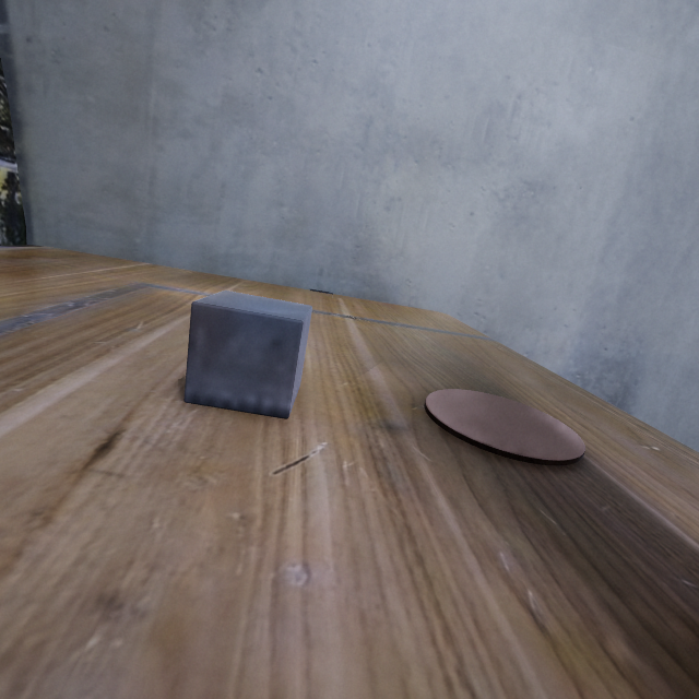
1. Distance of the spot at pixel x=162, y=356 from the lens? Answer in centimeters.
26.5
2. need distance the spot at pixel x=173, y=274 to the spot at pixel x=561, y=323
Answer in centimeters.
75.1
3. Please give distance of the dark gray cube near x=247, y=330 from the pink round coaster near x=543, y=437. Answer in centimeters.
18.2
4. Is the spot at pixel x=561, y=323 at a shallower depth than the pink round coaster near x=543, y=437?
No
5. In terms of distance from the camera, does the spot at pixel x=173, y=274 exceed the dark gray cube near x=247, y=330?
Yes
